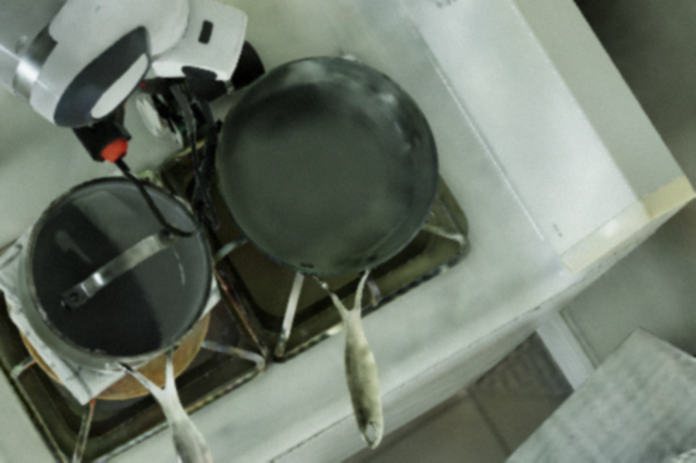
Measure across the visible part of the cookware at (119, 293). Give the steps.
Physical span ≈ 16.7 cm
Edges: (119, 175), (119, 361)
Span in the image = 361 − 175 = 186 px
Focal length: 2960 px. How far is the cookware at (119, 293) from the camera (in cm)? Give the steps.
Depth = focal length × physical span / span in the image = 2960 × 16.7 / 186 = 265.8 cm
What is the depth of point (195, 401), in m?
2.75
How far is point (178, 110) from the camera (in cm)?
267.2
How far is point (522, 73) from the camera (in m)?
2.60
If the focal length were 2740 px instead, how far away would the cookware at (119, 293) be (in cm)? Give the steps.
Depth = focal length × physical span / span in the image = 2740 × 16.7 / 186 = 246.0 cm
